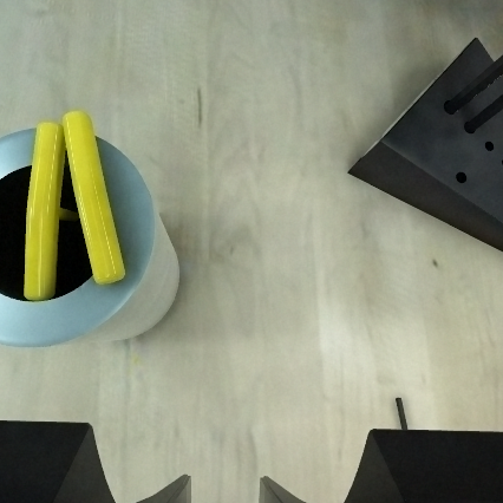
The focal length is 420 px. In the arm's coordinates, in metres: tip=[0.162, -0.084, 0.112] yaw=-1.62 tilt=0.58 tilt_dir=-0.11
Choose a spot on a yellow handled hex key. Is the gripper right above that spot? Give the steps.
Yellow handled hex key: pixel (92, 219)
Spot straight below the gripper: (217, 402)
Offset right in the image ≈ -0.056 m
Offset up in the image ≈ 0.095 m
Image right, in the arm's axes = (cos(yaw), sin(yaw)) = (cos(-1.62), sin(-1.62)) = (-0.049, -0.999)
Image up, in the arm's axes = (-sin(yaw), cos(yaw)) = (0.999, -0.049)
Move = offset right * image right + offset up * image up = -0.056 * (-0.049, -0.999) + 0.095 * (0.999, -0.049) = (0.098, 0.051) m
Goal = tip + move = (0.162, -0.084) + (0.098, 0.051) = (0.260, -0.033) m
Length of the move = sqrt(0.098^2 + 0.051^2) = 0.110 m
Lined up (within 0.02 m)? 0.110 >= 0.02, so no
